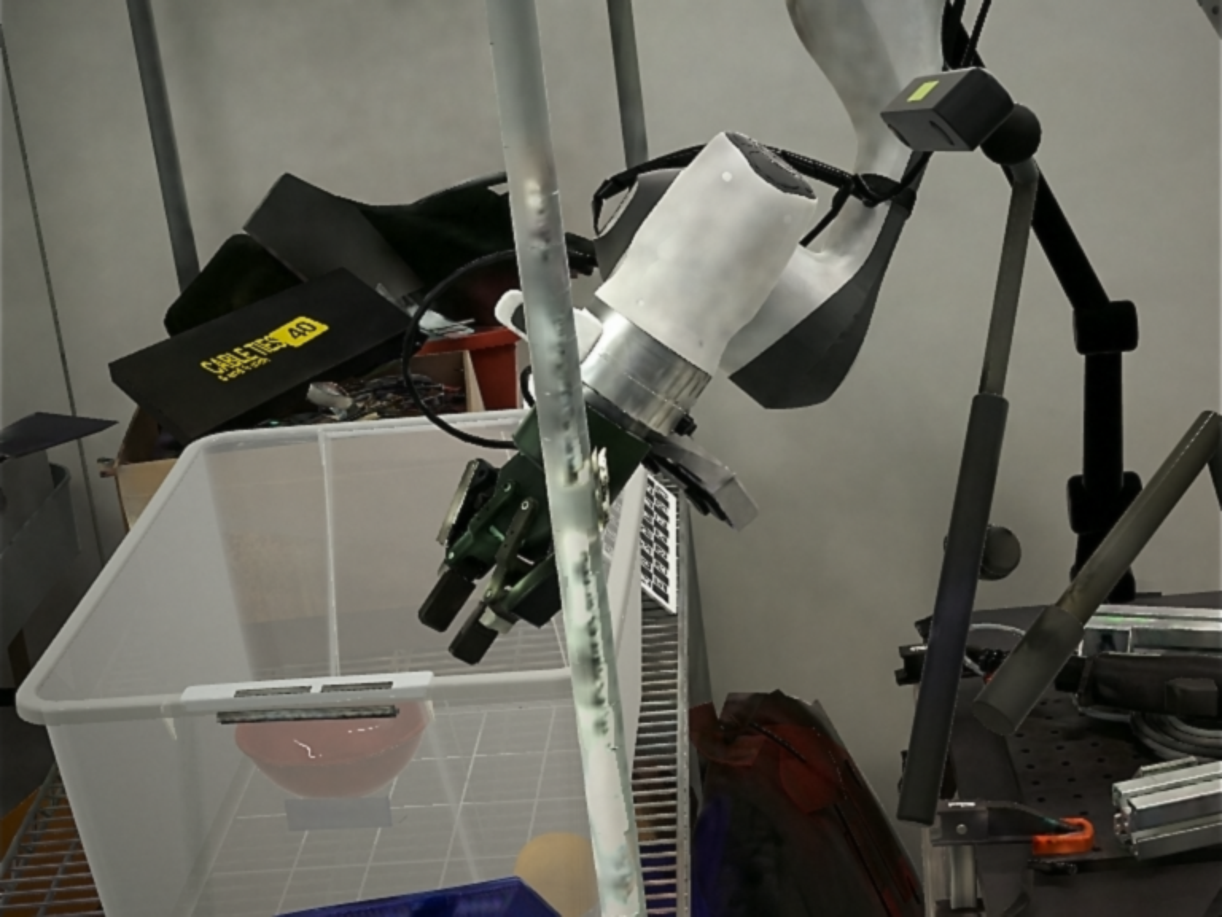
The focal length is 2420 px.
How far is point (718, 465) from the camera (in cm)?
147.3
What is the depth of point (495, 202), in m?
2.440
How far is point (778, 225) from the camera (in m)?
1.428
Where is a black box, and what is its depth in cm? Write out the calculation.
Location: (320, 322)
Edges: (143, 410), (395, 306)
Apparent size = sqrt((395 - 143)^2 + (410 - 306)^2) = 273 px
True size: about 25.6 cm
Distance = focal length * true size / apparent size = 2420 * 25.6 / 273 = 226.9 cm
